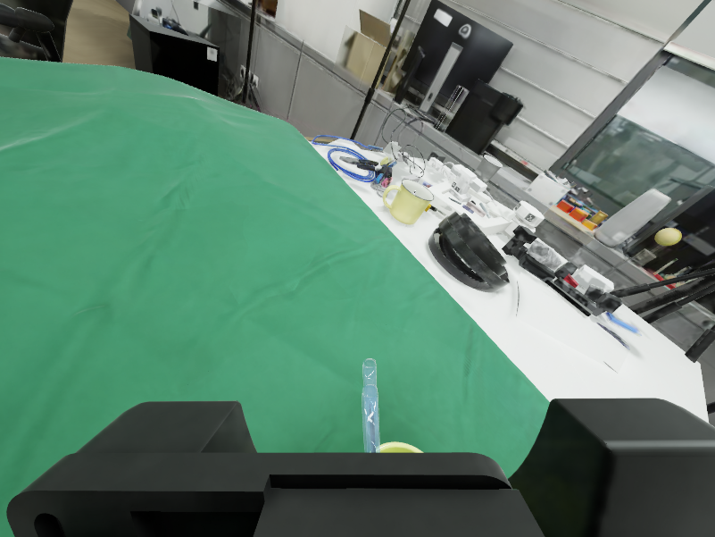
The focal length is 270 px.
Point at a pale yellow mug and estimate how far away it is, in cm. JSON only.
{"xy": [411, 204], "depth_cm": 68.2}
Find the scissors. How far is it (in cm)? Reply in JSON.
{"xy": [368, 405], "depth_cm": 14.5}
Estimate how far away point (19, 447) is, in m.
0.192
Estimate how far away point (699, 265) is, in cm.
112.0
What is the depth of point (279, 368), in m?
0.304
